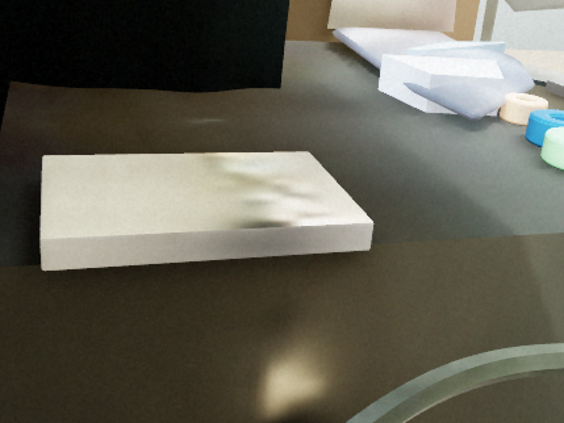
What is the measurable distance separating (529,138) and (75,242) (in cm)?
27.9

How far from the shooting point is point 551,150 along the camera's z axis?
0.376 metres

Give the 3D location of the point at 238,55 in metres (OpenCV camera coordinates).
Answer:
(-0.027, -0.099, 0.466)

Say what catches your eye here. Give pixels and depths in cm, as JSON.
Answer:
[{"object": "green toy ring", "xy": [556, 149], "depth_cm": 37.2}]

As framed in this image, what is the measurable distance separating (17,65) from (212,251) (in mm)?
255

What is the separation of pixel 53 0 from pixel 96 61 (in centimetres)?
4.1

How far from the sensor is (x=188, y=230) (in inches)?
9.69

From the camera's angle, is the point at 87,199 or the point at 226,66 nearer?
the point at 87,199

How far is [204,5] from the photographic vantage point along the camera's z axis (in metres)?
0.439

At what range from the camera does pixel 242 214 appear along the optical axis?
0.261 meters

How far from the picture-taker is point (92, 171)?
0.946 feet

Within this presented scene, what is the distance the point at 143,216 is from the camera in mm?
254

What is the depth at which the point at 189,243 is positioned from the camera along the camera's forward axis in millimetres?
247

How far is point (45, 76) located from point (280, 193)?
0.741 ft

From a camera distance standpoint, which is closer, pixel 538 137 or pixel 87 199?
pixel 87 199

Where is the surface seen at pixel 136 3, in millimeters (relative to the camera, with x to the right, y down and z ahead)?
(-86, -123, 434)

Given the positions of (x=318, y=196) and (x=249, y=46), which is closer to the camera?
(x=318, y=196)

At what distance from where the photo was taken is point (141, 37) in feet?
1.454
